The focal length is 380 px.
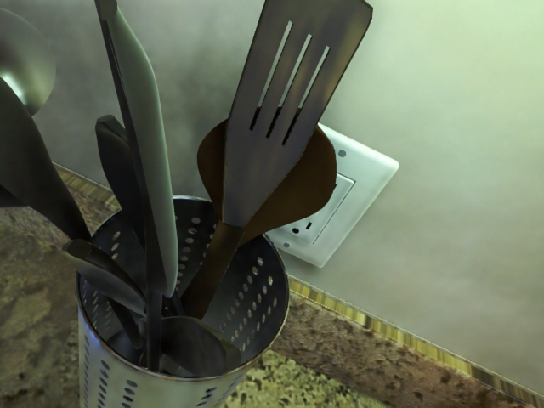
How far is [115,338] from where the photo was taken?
13.50 inches

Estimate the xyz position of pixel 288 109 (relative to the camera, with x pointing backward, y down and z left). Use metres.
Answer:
(-0.174, -0.044, -0.008)

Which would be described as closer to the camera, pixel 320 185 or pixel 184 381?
pixel 184 381

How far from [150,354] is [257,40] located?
18.2 centimetres

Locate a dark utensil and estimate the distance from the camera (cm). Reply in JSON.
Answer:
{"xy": [161, 239], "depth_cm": 11.8}

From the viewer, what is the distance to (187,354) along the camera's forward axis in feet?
0.615

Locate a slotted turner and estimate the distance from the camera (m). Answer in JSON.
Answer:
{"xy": [263, 165], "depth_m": 0.188}

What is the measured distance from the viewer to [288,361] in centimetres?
38.7

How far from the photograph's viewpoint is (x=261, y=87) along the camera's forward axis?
0.165 m

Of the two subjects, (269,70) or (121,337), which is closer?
(269,70)

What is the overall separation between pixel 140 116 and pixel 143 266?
0.726 feet

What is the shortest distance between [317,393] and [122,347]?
192mm

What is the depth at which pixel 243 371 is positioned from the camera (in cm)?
20.0

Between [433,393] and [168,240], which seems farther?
[433,393]

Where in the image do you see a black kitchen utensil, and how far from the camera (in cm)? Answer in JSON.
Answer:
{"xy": [91, 263], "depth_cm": 13.9}

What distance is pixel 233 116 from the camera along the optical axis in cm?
17.0

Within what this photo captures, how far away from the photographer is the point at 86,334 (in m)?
0.186

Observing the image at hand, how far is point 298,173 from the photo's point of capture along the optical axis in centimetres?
21.2

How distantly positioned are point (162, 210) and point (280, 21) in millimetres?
91

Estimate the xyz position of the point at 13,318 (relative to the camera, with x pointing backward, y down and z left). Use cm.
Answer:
(-32.7, 9.9, 22.5)
